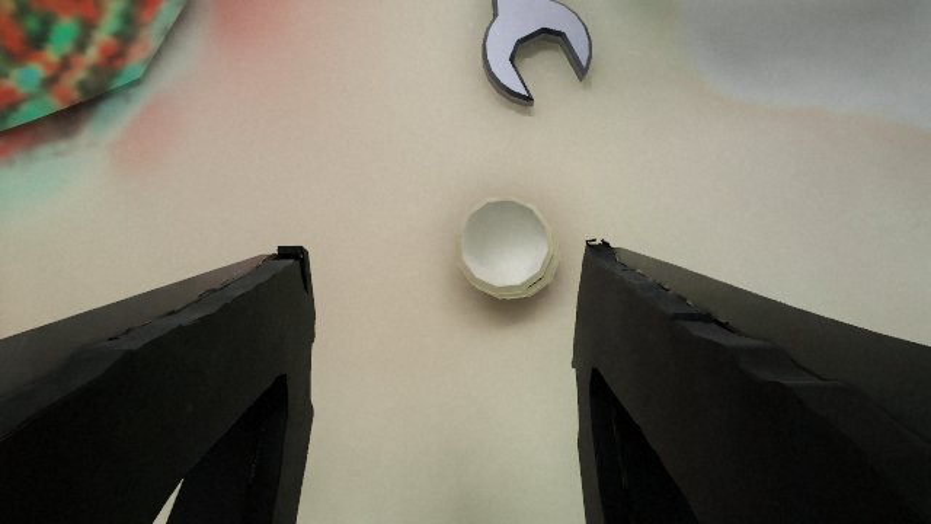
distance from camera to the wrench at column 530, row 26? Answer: Roughly 12.9 centimetres from the viewpoint.
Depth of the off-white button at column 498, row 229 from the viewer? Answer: 11.5 centimetres.
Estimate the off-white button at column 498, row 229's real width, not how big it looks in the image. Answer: Approximately 1.6 centimetres.
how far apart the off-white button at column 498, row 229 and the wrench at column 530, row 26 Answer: The distance is about 4.1 centimetres.
